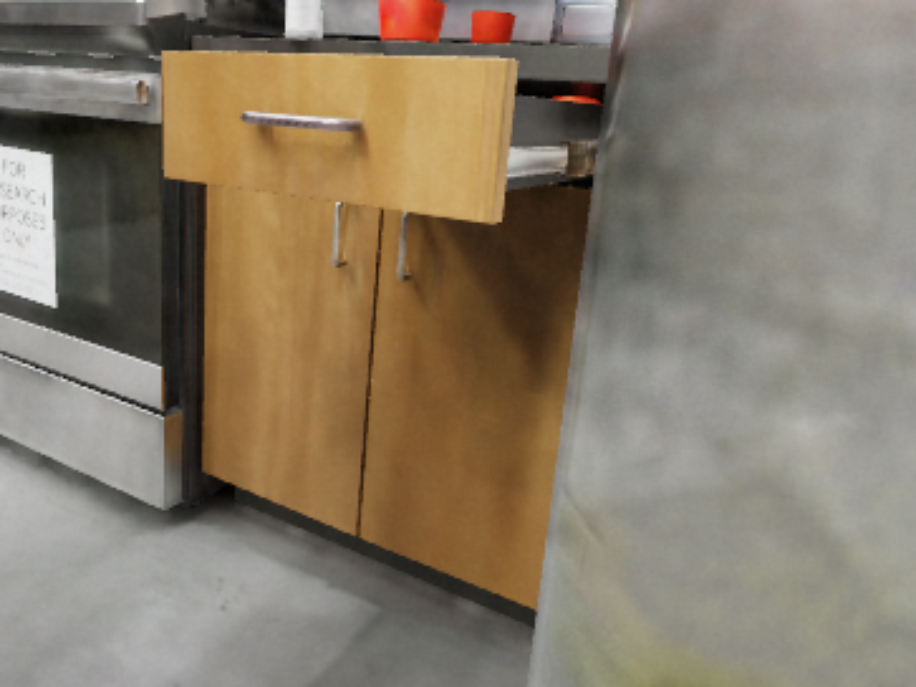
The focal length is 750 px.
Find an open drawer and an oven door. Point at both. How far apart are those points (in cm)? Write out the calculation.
Open drawer: at (452, 157), depth ~ 55.5 cm
Oven door: at (59, 236), depth ~ 135.0 cm
Offset across the image ~ 62.5 cm
Depth offset = 135.0 - 55.5 = 79.5 cm
Distance = sqrt(offset across the image**2 + depth offset**2) = sqrt(62.5**2 + 79.5**2) = 101.1 cm
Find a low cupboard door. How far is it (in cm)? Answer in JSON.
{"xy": [263, 294], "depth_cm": 122.8}
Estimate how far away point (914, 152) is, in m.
0.55
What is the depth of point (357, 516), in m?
1.21
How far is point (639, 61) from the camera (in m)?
0.65
